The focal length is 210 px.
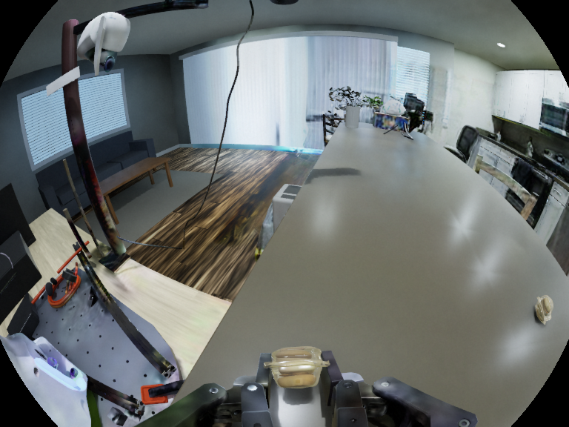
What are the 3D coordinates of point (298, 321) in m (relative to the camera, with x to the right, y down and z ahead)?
(0.014, 0.105, 0.190)

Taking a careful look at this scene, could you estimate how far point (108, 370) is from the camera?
0.175 meters

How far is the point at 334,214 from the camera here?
353 millimetres

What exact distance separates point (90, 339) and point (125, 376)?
4.22 inches

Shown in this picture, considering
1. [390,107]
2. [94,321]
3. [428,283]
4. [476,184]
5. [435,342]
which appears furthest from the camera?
[390,107]

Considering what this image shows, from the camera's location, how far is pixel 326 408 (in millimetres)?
115

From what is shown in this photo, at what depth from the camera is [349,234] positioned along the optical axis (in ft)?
1.005

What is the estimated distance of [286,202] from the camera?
1.060 m

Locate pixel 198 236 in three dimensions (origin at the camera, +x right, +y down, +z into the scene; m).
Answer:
(-0.759, 0.205, 1.774)

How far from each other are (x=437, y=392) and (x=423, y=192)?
1.417 ft

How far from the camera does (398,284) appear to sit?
221 mm

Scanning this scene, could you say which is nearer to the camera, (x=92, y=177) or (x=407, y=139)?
(x=92, y=177)

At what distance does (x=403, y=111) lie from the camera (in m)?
1.135

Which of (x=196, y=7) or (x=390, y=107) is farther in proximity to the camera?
(x=390, y=107)

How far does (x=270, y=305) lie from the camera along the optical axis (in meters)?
0.207

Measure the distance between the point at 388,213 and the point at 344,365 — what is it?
0.920ft

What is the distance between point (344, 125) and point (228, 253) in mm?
1233

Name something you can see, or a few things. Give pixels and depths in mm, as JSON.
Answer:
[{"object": "green plant", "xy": [378, 101], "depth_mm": 1088}, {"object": "clear plastic container", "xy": [299, 372], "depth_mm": 98}]
